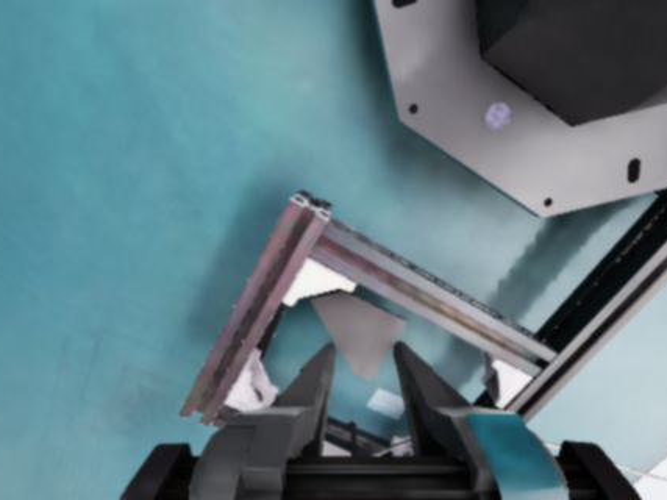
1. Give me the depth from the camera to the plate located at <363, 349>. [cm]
Approximately 16.0 cm.
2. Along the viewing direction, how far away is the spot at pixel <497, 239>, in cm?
Approximately 16.0 cm.
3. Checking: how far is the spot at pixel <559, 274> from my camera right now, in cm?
Approximately 16.4 cm.
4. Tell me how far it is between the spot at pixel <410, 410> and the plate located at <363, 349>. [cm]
Approximately 4.2 cm.
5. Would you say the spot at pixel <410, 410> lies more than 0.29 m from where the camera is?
Nope.
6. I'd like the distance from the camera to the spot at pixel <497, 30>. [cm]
Approximately 8.9 cm.
